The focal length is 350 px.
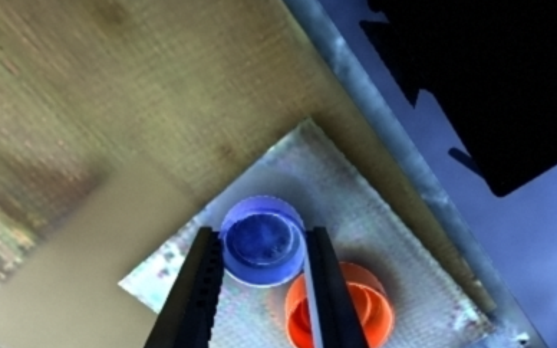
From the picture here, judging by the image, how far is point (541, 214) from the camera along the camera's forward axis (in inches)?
37.59

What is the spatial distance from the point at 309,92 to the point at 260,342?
9.9 cm

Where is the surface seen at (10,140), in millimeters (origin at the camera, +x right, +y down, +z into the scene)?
(-84, -10, 109)

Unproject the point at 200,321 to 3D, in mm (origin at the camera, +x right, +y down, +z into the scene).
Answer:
(-16, 30, 67)

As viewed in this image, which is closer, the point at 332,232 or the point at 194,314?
the point at 194,314

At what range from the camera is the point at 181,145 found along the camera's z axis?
111 mm

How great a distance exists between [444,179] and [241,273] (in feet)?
3.040

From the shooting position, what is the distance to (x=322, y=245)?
94mm

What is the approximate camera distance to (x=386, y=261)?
0.406 feet

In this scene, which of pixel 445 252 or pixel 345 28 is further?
pixel 345 28

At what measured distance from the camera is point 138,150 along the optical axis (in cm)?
11.1

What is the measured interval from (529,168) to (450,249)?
54.8 centimetres

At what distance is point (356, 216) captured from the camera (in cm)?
11.7

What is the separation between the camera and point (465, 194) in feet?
3.060

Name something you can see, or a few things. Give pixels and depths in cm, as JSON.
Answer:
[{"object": "blue cap", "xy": [267, 252], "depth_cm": 10.8}]

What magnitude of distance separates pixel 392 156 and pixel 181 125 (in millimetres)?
68

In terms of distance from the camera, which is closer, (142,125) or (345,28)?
(142,125)

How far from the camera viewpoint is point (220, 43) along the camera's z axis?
10.2 centimetres
